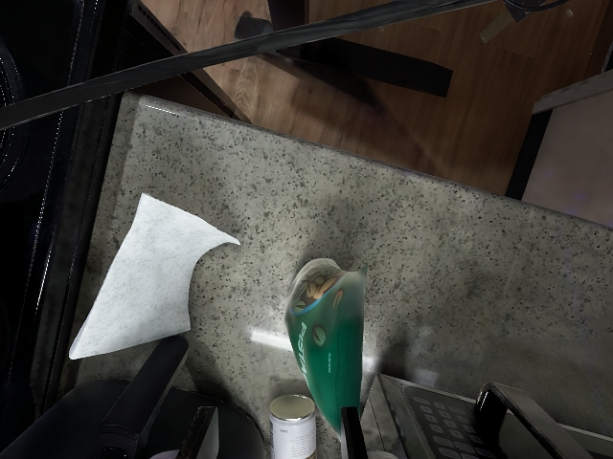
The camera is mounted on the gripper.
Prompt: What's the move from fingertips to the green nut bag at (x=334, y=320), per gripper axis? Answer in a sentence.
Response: Go 3.4 cm to the right, 0.2 cm up and 12.9 cm forward.

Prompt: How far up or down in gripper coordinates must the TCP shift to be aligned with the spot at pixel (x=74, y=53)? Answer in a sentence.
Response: For the arm to point straight at the spot at pixel (x=74, y=53), its up/down shift in the gripper's own frame is 23.0 cm up.

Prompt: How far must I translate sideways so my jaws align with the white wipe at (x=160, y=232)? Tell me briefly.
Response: Around 11.7 cm to the left.

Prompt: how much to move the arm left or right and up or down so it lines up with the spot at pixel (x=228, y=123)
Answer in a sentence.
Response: The move is 7.5 cm to the left and 17.5 cm up.

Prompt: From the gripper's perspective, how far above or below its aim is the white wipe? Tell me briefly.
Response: Estimate: 6.5 cm up.

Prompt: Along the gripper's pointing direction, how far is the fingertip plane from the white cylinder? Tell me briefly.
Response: 25.1 cm along the approach axis.

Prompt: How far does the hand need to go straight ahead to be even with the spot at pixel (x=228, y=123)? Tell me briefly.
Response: Estimated 28.2 cm.

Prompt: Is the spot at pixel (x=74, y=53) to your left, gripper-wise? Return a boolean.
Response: true

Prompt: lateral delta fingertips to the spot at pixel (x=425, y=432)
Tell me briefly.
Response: Estimate: 11.4 cm to the right.

